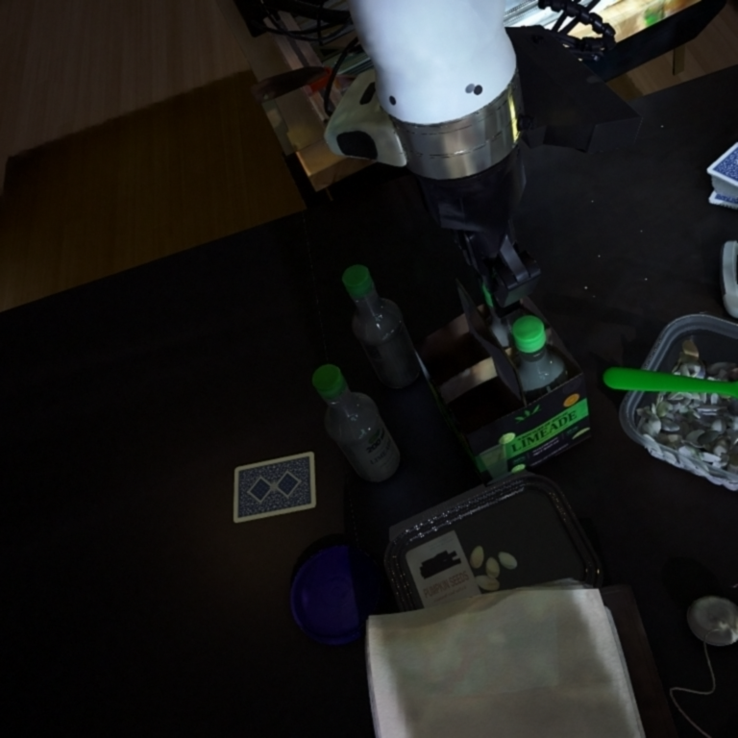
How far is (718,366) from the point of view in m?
0.723

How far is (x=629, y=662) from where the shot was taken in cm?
60.5

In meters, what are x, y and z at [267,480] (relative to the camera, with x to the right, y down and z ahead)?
(-0.104, 0.115, 0.824)

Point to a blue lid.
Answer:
(338, 598)

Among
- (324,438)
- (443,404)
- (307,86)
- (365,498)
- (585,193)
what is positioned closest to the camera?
(443,404)

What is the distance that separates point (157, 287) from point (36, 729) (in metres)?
0.525

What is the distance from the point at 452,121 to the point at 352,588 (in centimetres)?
43.7

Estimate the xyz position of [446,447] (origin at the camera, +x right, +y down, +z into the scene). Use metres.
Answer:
(0.076, 0.077, 0.790)

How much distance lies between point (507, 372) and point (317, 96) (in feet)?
1.734

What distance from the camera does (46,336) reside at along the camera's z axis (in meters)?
1.040

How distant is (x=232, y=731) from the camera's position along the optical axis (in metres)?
0.699

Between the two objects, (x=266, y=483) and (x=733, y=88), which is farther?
(x=733, y=88)

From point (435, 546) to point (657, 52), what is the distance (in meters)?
0.734

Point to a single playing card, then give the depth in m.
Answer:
[266,479], 0.826 m

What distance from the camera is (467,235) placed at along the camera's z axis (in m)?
0.588

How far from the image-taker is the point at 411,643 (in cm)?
61.1

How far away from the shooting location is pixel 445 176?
0.511m

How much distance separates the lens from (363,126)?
518 mm

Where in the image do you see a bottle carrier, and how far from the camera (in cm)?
[471,402], 80.7 cm

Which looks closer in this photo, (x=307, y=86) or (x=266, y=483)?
(x=266, y=483)
